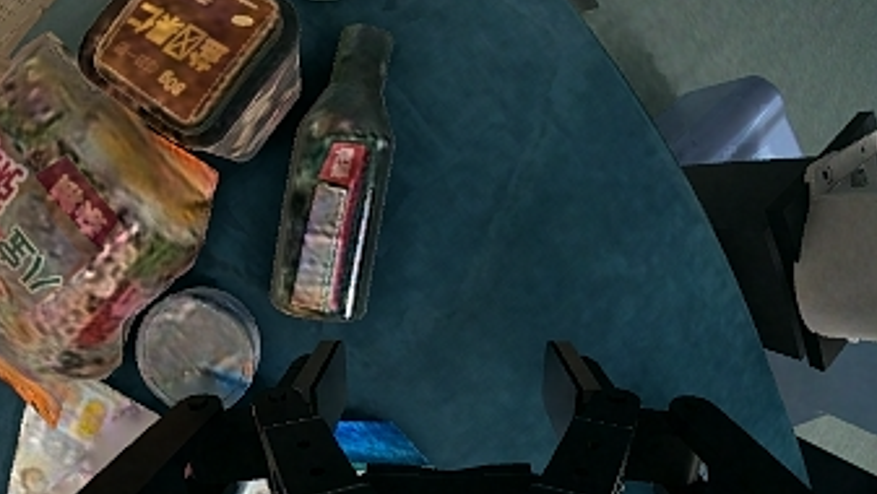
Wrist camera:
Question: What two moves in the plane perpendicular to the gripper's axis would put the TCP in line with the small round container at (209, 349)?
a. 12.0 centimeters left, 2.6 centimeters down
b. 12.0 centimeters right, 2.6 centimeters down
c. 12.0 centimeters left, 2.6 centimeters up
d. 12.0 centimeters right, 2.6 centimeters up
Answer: a

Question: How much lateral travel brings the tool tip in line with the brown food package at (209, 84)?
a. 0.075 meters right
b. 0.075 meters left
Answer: b

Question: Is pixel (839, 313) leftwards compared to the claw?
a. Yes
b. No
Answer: b

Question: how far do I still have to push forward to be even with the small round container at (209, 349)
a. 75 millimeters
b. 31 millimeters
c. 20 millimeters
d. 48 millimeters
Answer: a

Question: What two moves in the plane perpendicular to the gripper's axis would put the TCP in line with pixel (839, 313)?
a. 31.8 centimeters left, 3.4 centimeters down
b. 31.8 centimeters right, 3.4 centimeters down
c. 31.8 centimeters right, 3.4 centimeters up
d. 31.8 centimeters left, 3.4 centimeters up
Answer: b

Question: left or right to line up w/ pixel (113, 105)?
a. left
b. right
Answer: a

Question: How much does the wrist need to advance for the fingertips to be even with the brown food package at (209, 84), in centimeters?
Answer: 0.7 centimeters

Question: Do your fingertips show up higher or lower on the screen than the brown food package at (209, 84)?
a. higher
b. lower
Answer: b

